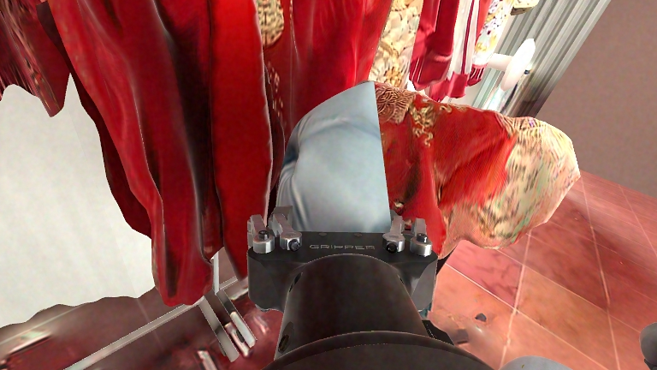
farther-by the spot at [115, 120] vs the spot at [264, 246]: 0.09 m
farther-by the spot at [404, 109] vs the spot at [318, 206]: 0.25 m
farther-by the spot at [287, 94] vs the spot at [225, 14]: 0.16 m
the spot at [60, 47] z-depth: 0.28 m
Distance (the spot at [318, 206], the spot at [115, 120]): 0.18 m
